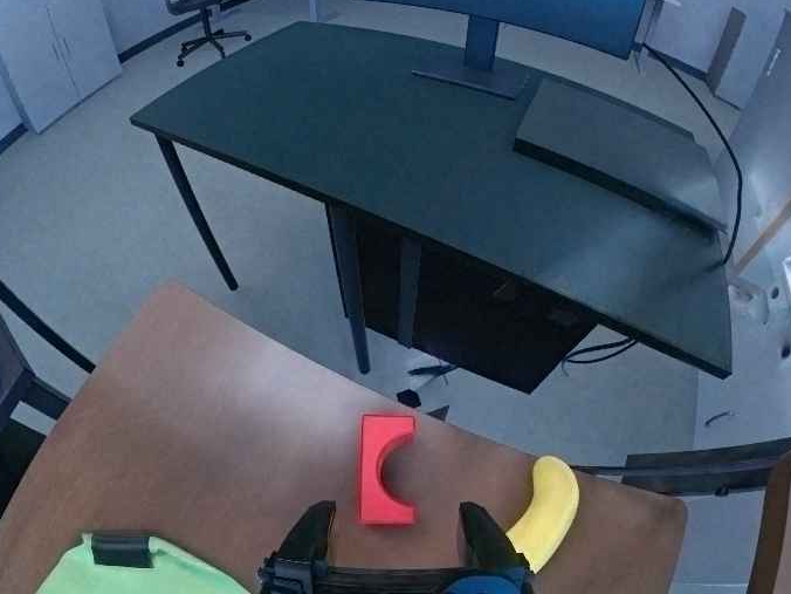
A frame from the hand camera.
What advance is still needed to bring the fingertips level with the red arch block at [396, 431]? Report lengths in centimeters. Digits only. 4.3
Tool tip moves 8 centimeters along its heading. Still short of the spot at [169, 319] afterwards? yep
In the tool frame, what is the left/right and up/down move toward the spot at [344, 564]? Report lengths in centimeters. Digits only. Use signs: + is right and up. -3.0, -4.8
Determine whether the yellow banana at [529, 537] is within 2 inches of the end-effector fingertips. nope
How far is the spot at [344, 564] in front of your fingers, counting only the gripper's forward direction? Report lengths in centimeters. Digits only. 2.3
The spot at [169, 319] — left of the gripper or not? yep
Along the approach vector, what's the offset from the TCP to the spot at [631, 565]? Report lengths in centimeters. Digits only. 1.4
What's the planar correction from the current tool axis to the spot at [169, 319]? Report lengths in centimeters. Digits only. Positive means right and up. -17.9, 8.0
